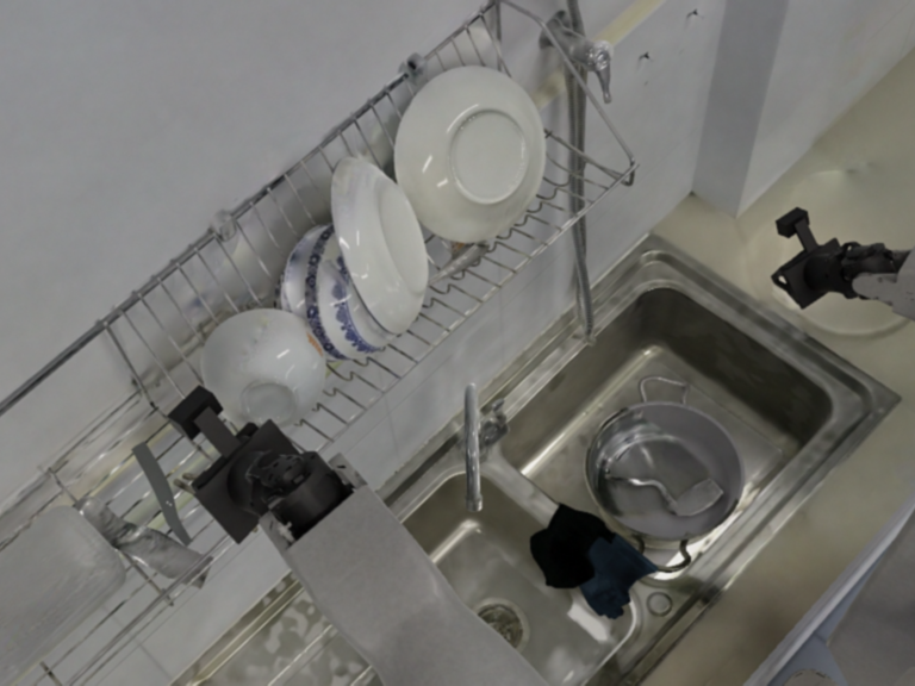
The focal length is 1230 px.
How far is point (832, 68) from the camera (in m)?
2.083
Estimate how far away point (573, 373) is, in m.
2.157
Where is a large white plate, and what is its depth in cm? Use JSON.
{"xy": [496, 135], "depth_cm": 140.4}
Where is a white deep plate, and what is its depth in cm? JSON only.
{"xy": [396, 288], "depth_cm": 129.2}
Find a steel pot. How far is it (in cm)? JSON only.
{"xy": [678, 431], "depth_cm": 221.2}
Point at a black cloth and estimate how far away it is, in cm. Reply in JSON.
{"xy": [574, 541], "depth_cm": 192.5}
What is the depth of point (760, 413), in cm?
220.5
